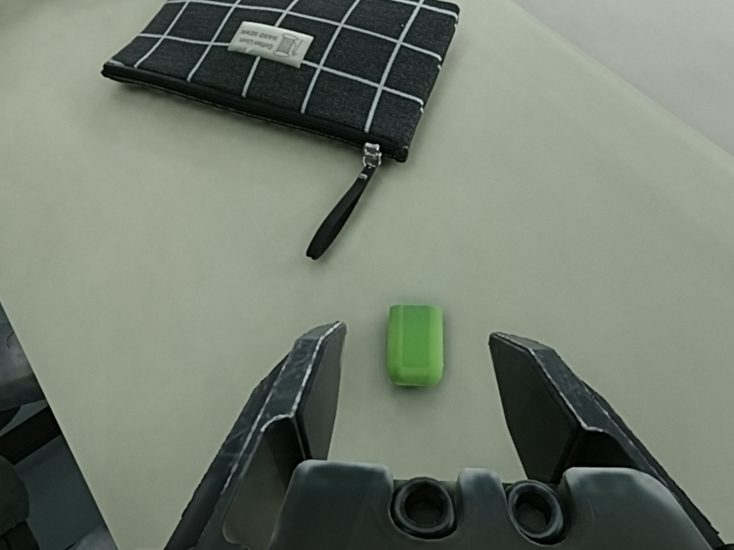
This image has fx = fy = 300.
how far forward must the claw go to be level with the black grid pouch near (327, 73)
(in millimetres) The forward distance from the fingertips along the tool axis to the black grid pouch near (327, 73) is 147 millimetres.
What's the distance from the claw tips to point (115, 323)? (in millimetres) The gap between the jaw tips and point (115, 323) is about 167 millimetres.
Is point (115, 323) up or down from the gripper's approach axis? To aim directly at point (115, 323), the end effector must shift, in its own frame, down.
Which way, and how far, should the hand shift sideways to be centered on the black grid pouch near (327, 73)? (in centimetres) Seen from the wrist camera, the black grid pouch near (327, 73) is offset from the fingertips by 5.3 centimetres to the left.
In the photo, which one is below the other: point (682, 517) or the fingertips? In the photo, point (682, 517) is below the fingertips.
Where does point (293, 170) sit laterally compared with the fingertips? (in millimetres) The left/right displacement of point (293, 170) relative to the tool tip is 75 millimetres to the left.
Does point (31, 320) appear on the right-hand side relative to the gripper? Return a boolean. false
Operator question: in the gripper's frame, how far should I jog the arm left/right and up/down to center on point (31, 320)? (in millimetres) The sideways and vertical offset from the gripper's axis to point (31, 320) is 206 millimetres to the left and 22 millimetres down.
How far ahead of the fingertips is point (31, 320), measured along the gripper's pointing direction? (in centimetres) Along the gripper's pointing direction, point (31, 320) lies ahead of the fingertips by 4.5 centimetres.
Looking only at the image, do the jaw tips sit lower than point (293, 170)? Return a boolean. True.
